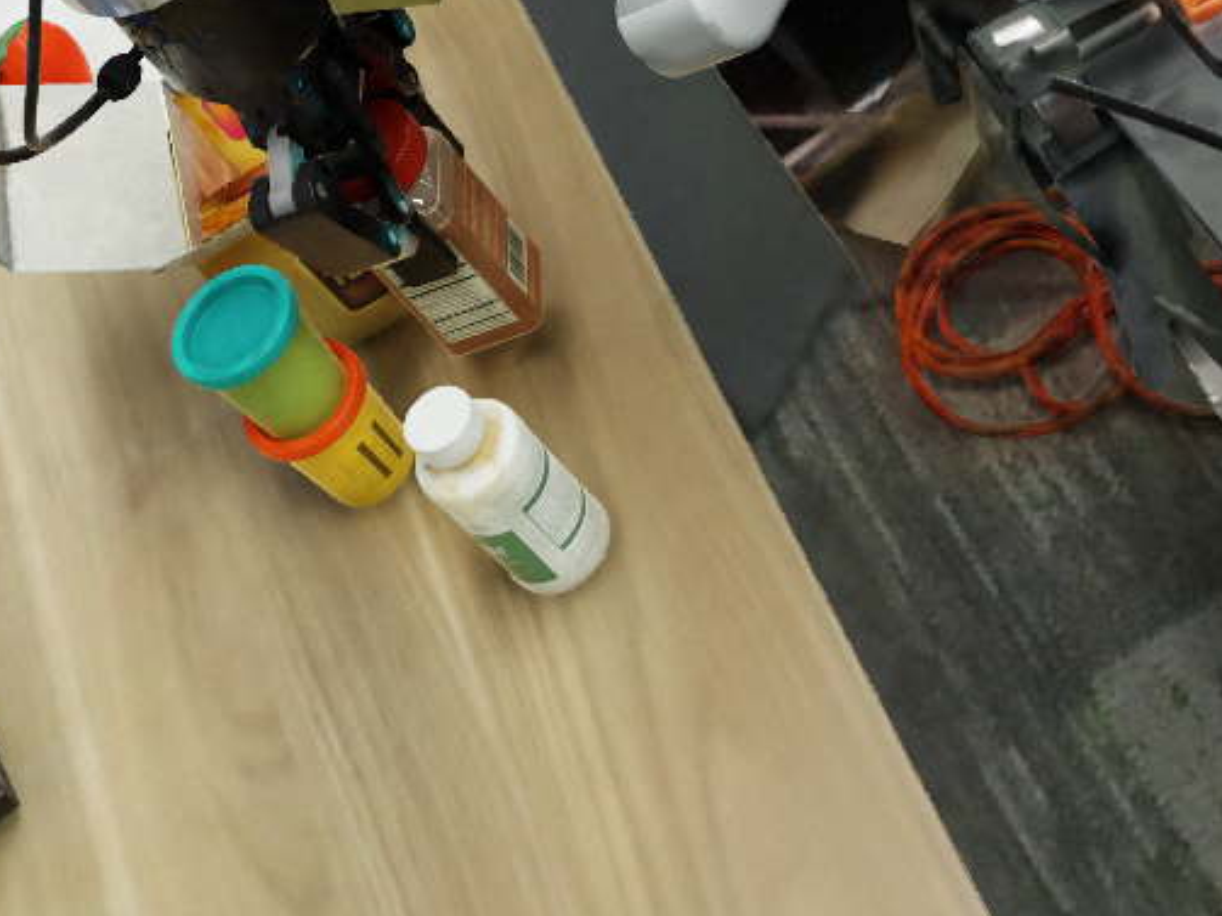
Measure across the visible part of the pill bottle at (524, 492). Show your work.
True size ≈ 4.2 cm
Edges: (476, 541), (558, 459)
Size in the image = √((558 - 476)² + (541 - 459)²) = 116 px
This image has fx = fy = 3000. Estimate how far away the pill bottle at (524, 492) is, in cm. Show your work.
Depth = focal length × true size / size in the image = 3000 × 4.2 / 116 = 108.6 cm
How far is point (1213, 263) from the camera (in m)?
2.31
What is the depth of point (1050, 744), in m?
2.23
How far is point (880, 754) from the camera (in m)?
1.01
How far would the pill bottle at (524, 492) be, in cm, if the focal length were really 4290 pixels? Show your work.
Depth = focal length × true size / size in the image = 4290 × 4.2 / 116 = 155.3 cm
